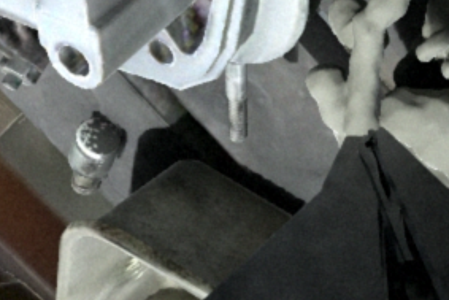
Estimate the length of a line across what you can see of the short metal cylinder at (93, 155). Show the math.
Actual size ≈ 1.9 cm
Opposite edges: (70, 148), (114, 163)
Apparent size = √((114 - 70)² + (163 - 148)²) = 46 px
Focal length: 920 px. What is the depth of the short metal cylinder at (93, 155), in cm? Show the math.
Distance from the camera = focal length · actual size / apparent size = 920 · 1.9 / 46 = 38.0 cm
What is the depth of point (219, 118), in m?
0.36
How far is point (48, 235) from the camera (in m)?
1.16
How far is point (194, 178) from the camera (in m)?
0.36
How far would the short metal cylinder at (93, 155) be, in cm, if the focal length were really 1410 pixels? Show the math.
Distance from the camera = focal length · actual size / apparent size = 1410 · 1.9 / 46 = 58.2 cm
